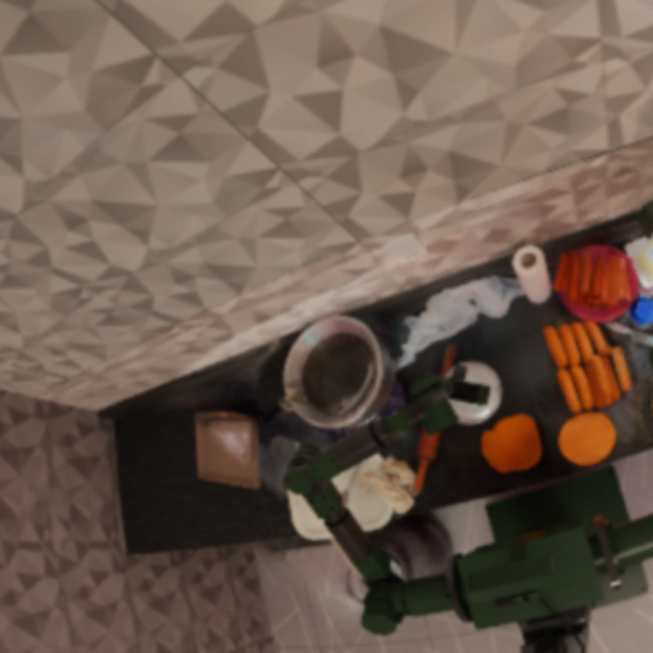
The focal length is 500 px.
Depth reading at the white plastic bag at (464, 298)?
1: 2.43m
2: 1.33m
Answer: 2
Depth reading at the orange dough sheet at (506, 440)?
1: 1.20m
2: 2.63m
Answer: 1
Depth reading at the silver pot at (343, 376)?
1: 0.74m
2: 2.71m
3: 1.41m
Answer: 3
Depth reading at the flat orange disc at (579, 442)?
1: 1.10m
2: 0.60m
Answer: 1
